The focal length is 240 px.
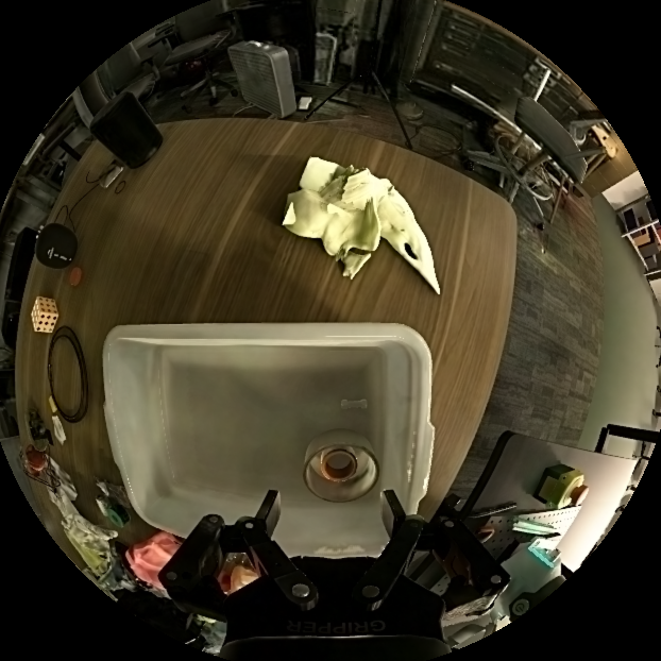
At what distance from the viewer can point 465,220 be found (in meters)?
0.31

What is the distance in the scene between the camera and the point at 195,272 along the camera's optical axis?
295mm

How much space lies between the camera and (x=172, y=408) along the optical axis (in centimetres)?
28.1

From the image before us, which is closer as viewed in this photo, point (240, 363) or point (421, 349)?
point (421, 349)

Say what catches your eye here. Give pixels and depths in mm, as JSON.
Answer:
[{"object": "box fan", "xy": [254, 78], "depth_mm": 799}, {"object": "pale yellow-green cloth", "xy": [335, 214], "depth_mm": 260}]

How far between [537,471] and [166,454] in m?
0.63

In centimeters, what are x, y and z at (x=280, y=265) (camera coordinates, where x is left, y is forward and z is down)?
(6.5, 29.8, -8.5)

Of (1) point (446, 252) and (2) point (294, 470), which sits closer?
(2) point (294, 470)

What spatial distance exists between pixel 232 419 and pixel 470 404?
12.91 inches

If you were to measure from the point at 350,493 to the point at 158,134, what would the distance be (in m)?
0.72

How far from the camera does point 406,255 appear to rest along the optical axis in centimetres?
28.6

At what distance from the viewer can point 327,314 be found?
11.60 inches

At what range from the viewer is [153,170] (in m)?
0.31

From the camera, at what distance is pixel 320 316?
294mm

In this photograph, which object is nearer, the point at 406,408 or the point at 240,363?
the point at 406,408

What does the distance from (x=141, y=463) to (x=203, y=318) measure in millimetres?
225

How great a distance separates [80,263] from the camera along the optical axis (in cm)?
29.4

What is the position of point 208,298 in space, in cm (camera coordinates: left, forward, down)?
(16.5, 29.4, -4.4)
